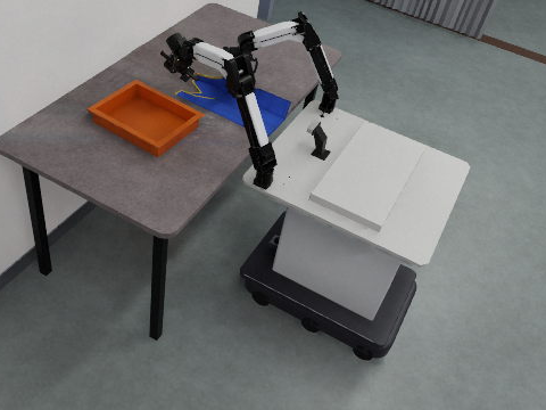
(1) Where along the depth axis is the surface at 223,220, counting from the camera?
Solution: About 3.04 metres
(2) Checking: how far is the surface at 272,349 from the orange container at 148,120?
Solution: About 1.09 metres
(3) what depth is the orange container at 148,120 at
Solution: About 2.31 metres
(4) Pick the nearer of the surface at 329,408 and the surface at 281,57.
Solution: The surface at 329,408
(5) How far does the surface at 272,349 lie from the point of view of this shot?
Solution: About 2.54 metres
(6) For this image, determine the depth of the surface at 291,88.
Solution: About 2.65 metres
(7) What's the depth to the surface at 167,331?
Solution: About 2.51 metres
(8) From the camera, how far is the surface at 398,287?
Solution: About 2.71 metres
